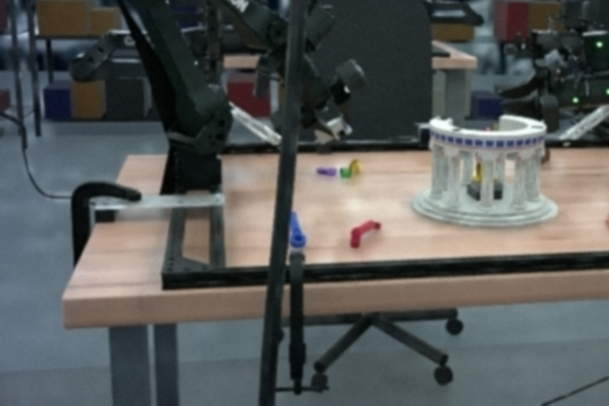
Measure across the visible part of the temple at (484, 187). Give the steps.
Real span ~ 14.4 cm
Opposite edges: (484, 131), (484, 228)
Span in the image = 228 - 131 = 97 px
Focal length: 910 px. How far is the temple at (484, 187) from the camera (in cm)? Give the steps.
Distance from the camera = focal length * real span / span in the image = 910 * 14.4 / 97 = 135.1 cm
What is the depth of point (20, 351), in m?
2.790
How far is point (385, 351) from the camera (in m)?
2.879
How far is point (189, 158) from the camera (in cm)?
139.4
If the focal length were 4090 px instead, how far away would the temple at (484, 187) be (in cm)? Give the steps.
Distance from the camera = focal length * real span / span in the image = 4090 * 14.4 / 97 = 607.2 cm
